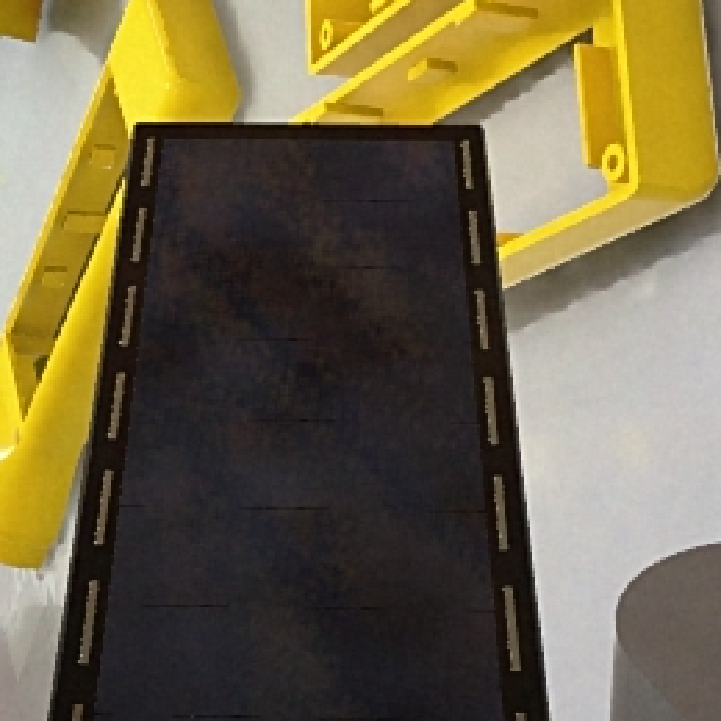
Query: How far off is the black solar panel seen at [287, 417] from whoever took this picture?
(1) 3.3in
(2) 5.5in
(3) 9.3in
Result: (2) 5.5in
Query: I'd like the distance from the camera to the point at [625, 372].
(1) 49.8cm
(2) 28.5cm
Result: (2) 28.5cm
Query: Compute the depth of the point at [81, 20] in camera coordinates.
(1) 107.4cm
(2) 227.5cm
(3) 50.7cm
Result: (3) 50.7cm
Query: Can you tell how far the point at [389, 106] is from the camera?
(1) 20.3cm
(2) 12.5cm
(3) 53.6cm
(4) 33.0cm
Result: (4) 33.0cm
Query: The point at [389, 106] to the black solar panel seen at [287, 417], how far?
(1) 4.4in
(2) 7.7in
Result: (2) 7.7in
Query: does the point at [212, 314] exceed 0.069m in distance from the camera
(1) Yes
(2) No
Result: (1) Yes
